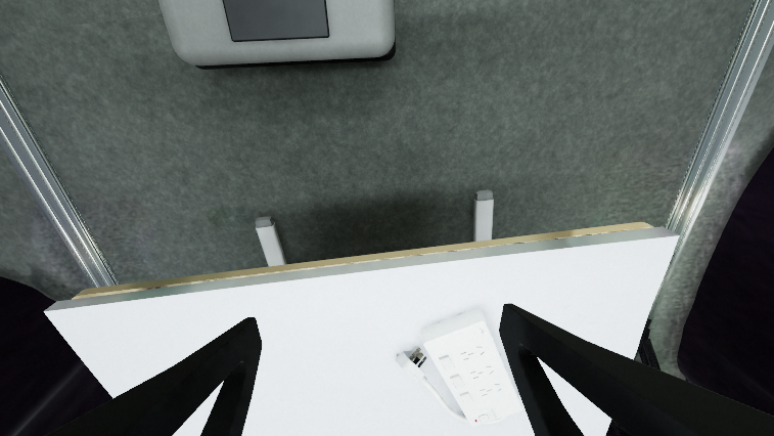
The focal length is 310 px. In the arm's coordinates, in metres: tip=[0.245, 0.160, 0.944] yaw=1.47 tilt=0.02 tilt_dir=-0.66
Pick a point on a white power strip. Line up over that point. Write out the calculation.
White power strip: pixel (466, 366)
Where the gripper would land: (370, 102)
Offset right in the image ≈ 0.123 m
Offset up in the image ≈ -0.291 m
Image right, in the arm's axes = (cos(yaw), sin(yaw)) = (cos(1.47), sin(1.47)) = (0.101, 0.995)
Image up, in the arm's axes = (-sin(yaw), cos(yaw)) = (-0.995, 0.101)
Move = offset right × image right + offset up × image up = 0.123 × (0.101, 0.995) + (-0.291) × (-0.995, 0.101) = (0.302, 0.093) m
Goal = tip + move = (0.245, 0.160) + (0.302, 0.093) = (0.547, 0.253) m
Distance to move = √(0.302² + 0.093²) = 0.316 m
Already lined up (within 0.02 m)? 0.316 ≥ 0.02, so no
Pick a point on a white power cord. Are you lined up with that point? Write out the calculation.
White power cord: pixel (405, 363)
Where the gripper would land: (370, 102)
Offset right in the image ≈ 0.035 m
Offset up in the image ≈ -0.276 m
Image right, in the arm's axes = (cos(yaw), sin(yaw)) = (cos(1.47), sin(1.47)) = (0.101, 0.995)
Image up, in the arm's axes = (-sin(yaw), cos(yaw)) = (-0.995, 0.101)
Move = offset right × image right + offset up × image up = 0.035 × (0.101, 0.995) + (-0.276) × (-0.995, 0.101) = (0.278, 0.007) m
Goal = tip + move = (0.245, 0.160) + (0.278, 0.007) = (0.523, 0.167) m
Distance to move = √(0.278² + 0.007²) = 0.278 m
Lined up (within 0.02 m)? 0.278 ≥ 0.02, so no
